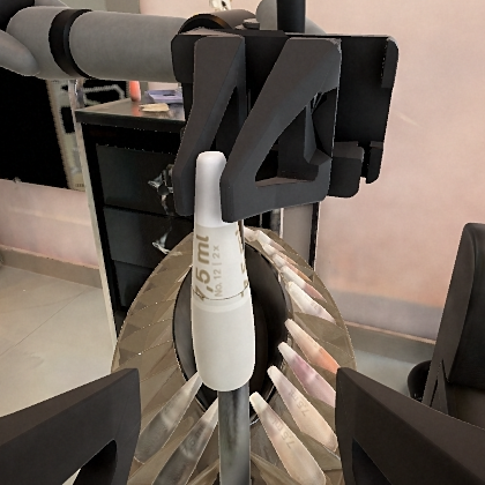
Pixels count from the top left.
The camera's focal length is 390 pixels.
- forward reach from the jaw tips to the white bottle at column 223, row 322: 43 mm.
- fingertip offset to the polish bottle at column 306, row 411: Right 47 mm, down 176 mm, forward 228 mm.
- camera range to the spot at column 226, row 314: 129 mm.
- distance, fingertips to the spot at column 305, row 290: 425 mm.
- gripper approach offset of the spot at column 241, row 416: 152 mm.
